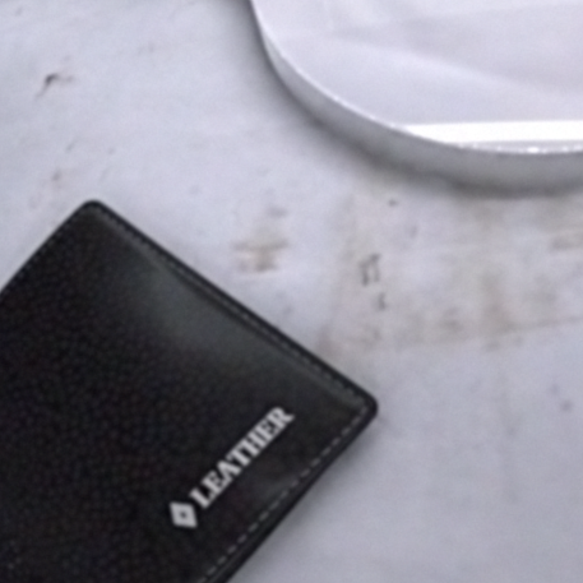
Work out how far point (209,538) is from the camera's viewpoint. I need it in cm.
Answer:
13.2 cm
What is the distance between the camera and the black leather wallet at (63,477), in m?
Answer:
0.145 m
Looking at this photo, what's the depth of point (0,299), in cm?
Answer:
17.0 cm
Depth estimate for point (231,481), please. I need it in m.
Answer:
0.137 m
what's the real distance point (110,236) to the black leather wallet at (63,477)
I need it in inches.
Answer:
2.5 in
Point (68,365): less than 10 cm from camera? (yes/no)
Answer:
no
